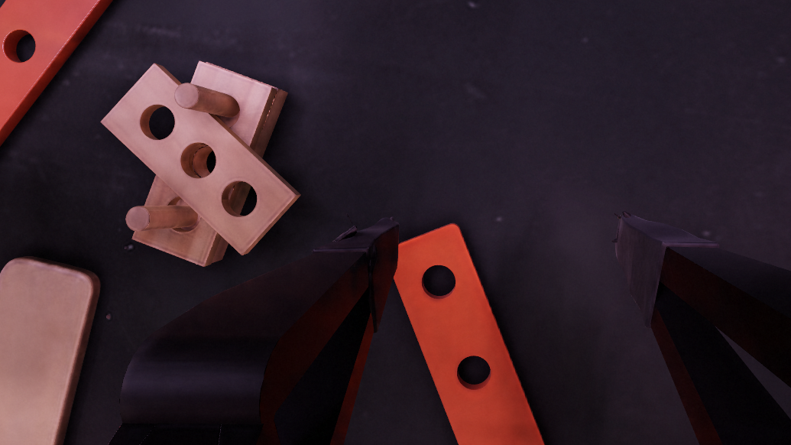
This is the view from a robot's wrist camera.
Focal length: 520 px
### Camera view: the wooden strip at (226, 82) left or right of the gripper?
Left

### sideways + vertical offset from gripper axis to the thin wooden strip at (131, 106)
Left: 12.8 centimeters, up: 1.3 centimeters

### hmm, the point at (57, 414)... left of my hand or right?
Left

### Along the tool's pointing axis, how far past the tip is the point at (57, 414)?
~0.7 centimeters

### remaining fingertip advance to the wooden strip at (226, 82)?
~5.9 centimeters

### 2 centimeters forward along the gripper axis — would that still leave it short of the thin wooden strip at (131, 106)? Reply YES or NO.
YES

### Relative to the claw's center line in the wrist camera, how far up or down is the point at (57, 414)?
Down: 9.4 centimeters

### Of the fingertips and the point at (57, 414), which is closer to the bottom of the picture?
The point at (57, 414)

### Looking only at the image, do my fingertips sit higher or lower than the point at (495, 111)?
Lower

